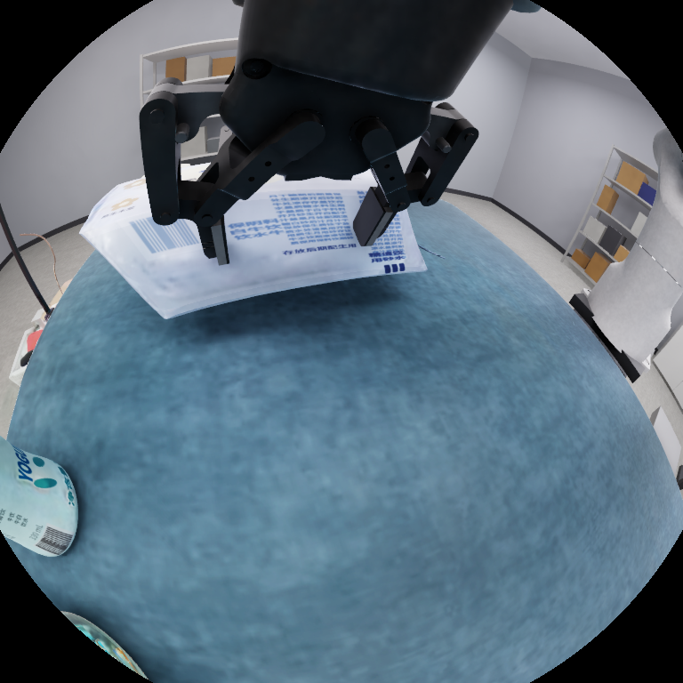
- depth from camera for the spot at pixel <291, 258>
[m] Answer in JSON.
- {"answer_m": 0.171}
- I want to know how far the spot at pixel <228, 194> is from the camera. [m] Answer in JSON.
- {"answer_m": 0.091}
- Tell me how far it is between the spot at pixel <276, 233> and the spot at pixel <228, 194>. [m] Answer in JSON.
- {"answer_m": 0.069}
